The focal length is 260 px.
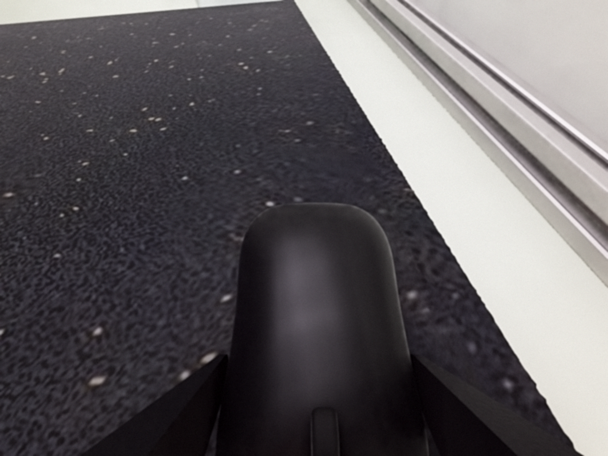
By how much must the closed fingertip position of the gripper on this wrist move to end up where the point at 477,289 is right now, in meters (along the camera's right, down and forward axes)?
(0.103, -0.010, 0.068)

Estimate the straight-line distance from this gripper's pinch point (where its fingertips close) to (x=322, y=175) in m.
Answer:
0.137

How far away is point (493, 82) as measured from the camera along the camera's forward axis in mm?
217

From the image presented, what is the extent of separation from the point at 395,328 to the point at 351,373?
21mm

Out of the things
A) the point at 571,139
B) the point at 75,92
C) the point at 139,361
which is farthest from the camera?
the point at 75,92

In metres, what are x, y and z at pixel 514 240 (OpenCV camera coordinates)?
(0.148, 0.009, 0.179)

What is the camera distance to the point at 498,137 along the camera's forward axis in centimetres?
22.1

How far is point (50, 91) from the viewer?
0.262 meters

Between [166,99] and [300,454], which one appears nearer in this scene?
[300,454]

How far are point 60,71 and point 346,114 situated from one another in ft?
1.061

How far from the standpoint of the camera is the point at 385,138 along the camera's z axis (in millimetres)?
240

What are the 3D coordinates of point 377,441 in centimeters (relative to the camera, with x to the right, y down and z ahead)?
(2.0, 5.8, 6.9)

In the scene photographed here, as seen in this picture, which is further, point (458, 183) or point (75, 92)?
point (75, 92)

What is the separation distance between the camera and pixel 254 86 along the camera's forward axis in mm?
267

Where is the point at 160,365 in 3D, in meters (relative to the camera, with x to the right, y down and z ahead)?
(-0.070, 0.068, 0.125)

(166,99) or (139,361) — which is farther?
(166,99)

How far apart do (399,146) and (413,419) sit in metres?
0.214

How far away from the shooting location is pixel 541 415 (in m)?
0.114

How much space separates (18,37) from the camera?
0.335 m

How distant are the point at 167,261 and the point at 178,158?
3.65 inches

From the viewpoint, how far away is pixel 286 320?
0.078 m

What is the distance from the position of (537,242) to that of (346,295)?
0.179 metres

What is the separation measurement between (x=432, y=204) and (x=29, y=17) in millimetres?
658

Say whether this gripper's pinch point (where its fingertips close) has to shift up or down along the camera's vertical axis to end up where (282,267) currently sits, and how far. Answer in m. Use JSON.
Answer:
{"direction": "up", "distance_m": 0.035}

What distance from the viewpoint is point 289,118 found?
9.30 inches

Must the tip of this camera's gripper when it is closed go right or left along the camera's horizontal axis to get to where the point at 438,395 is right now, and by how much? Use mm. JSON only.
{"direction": "right", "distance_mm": 33}

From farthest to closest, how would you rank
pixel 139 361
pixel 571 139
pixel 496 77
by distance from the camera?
pixel 496 77 → pixel 571 139 → pixel 139 361
